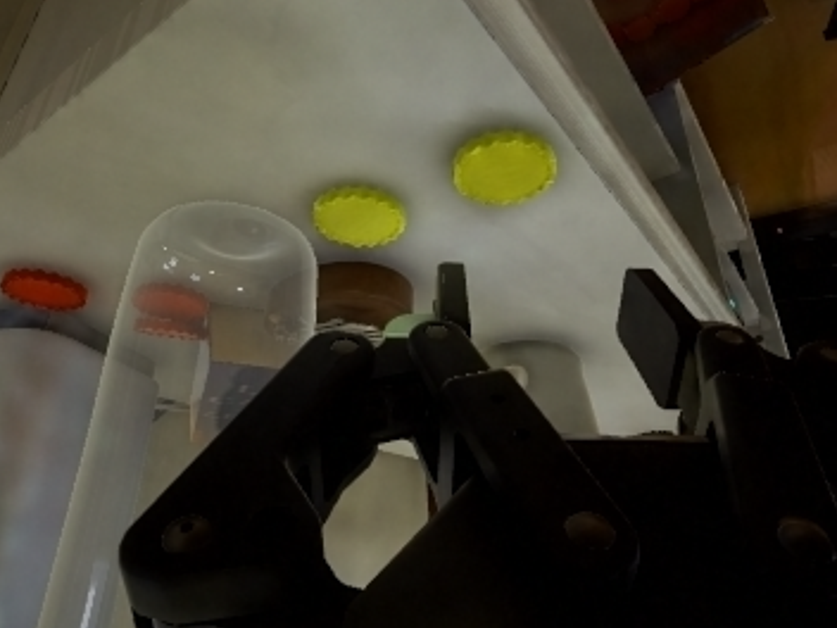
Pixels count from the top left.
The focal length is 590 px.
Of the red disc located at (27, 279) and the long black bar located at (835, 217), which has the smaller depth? The red disc, by the look of it.
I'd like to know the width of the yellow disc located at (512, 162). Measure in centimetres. I'd estimate 3.2 cm.
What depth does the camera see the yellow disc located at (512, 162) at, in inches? Its depth is about 7.0 in.
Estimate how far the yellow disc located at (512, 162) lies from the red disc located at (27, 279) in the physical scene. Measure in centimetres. It's about 20.6 cm.
